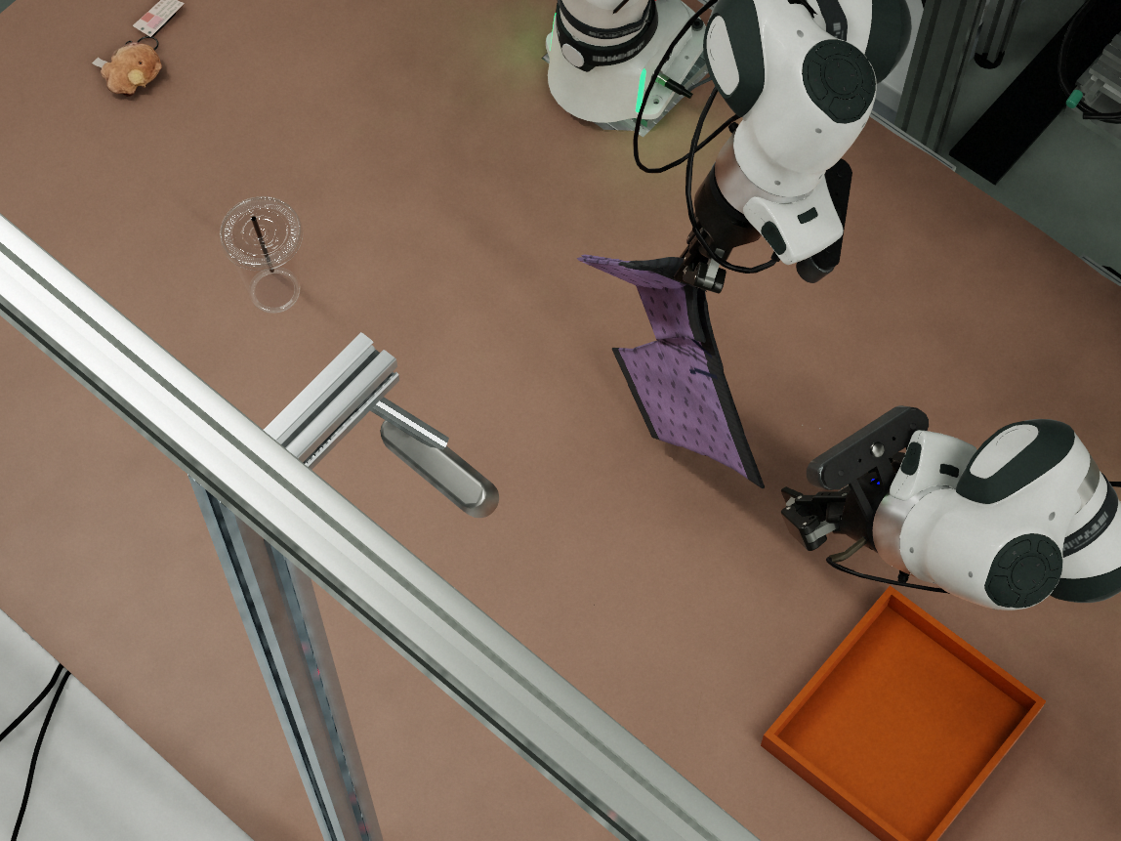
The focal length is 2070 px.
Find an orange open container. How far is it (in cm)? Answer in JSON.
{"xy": [894, 718], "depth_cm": 231.5}
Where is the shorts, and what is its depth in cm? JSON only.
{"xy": [672, 384], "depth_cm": 227.1}
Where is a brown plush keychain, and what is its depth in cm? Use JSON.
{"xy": [141, 67], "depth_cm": 268.2}
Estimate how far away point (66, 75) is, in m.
2.726
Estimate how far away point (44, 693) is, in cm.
234.5
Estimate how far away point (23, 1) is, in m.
2.780
